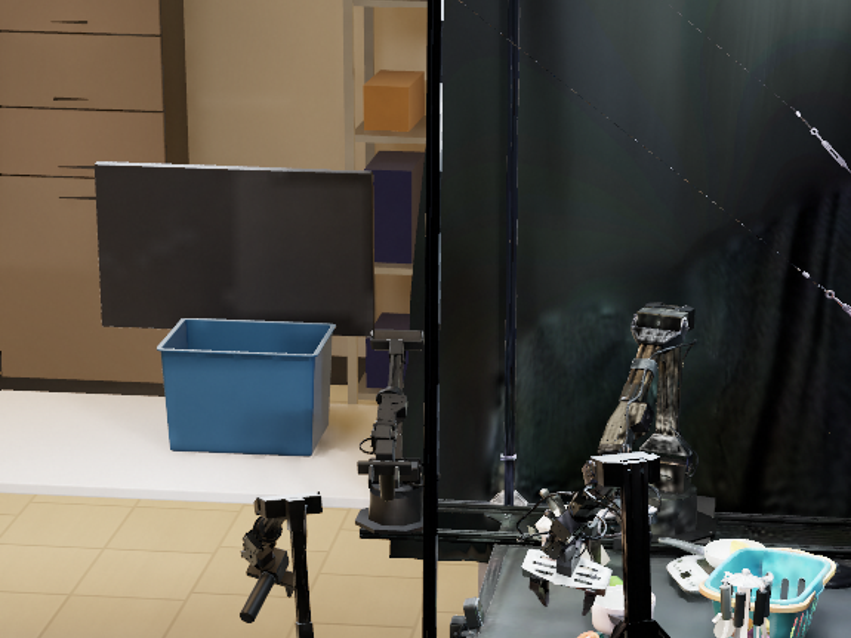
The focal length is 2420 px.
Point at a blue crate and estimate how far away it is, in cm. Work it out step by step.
Position in the image: (237, 394)
Edges: (164, 383), (329, 390)
Apparent size = sqrt((329 - 164)^2 + (390 - 383)^2) = 165 px
Actual size ≈ 37.2 cm
Distance from the camera = focal length * actual size / apparent size = 2420 * 37.2 / 165 = 545.6 cm
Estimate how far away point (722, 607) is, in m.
4.023
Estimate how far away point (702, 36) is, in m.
4.556
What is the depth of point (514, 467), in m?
4.834
